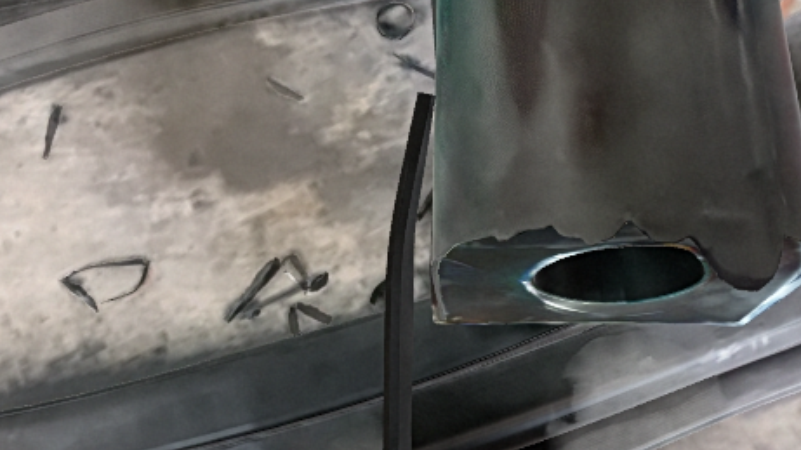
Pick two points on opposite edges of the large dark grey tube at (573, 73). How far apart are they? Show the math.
Actual size ~ 13.2 cm
Endpoints: (436, 73), (794, 73)
Size in the image = 794 - 436 = 358 px
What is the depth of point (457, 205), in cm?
25.7
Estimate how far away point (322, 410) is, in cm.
90.2
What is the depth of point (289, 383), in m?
0.919
